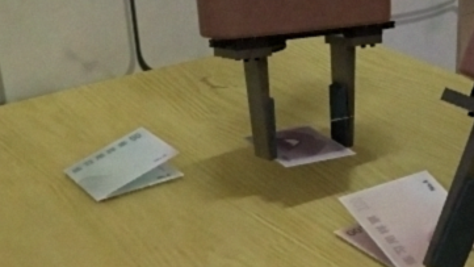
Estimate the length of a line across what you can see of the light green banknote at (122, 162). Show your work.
Physical size ≈ 8.3 cm
Endpoints: (71, 178), (173, 148)
Size in the image = √((173 − 71)² + (178 − 148)²) = 106 px
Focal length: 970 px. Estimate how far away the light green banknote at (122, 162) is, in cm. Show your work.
Depth = focal length × physical size / size in the image = 970 × 8.3 / 106 = 76.0 cm
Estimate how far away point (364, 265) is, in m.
0.616
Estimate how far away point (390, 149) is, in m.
0.777
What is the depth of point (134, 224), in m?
0.680
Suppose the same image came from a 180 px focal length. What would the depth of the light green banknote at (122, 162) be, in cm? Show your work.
Depth = focal length × physical size / size in the image = 180 × 8.3 / 106 = 14.1 cm
